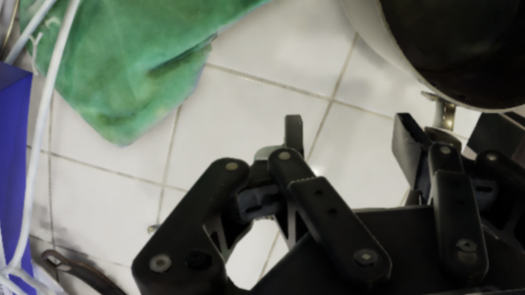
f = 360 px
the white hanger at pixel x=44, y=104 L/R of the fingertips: left
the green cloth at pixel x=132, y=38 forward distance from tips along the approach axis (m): 0.073
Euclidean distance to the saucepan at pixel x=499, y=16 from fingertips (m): 0.200
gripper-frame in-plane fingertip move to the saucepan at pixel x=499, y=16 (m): 0.155 right / 0.050 up
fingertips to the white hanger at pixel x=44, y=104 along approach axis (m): 0.037
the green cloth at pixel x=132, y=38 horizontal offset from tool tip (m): 0.133 left
